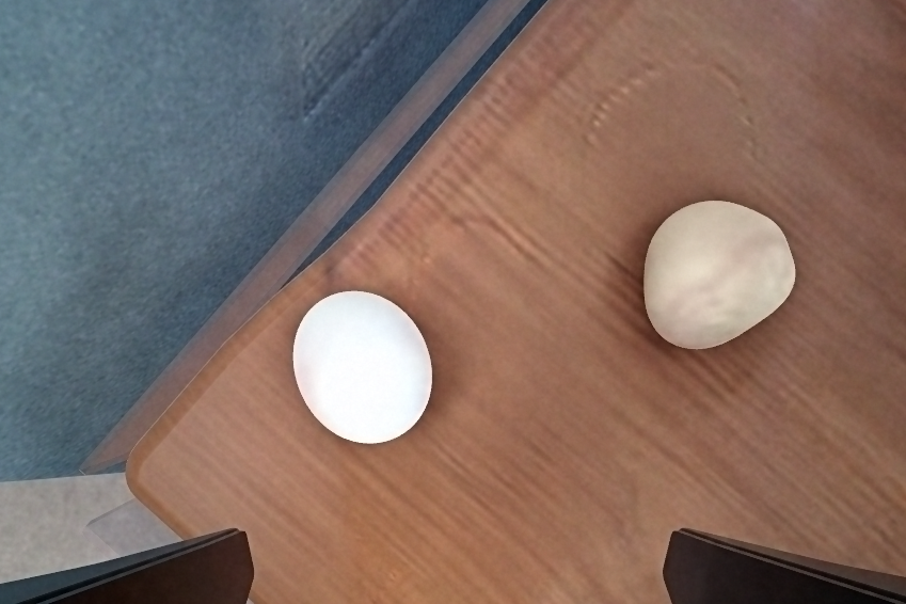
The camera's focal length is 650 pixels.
Pointing the fingers straight at the pale potato near <749, 264> calls for a shift of 4 in right and 0 in up.
The side offset from the fingertips to the white toy egg near <375, 361> works out to 1 in left.
Measured sideways from the fingers, the position of the surface at <783, 394> is 5 in right.
Depth-wise, along the approach, the white toy egg near <375, 361> lies in front of the fingers by 3 in.
The axial distance from the jaws to the pale potato near <749, 264> is 4 in.
The TCP must translate sideways to align with the surface at <1, 124>, by 5 in left.
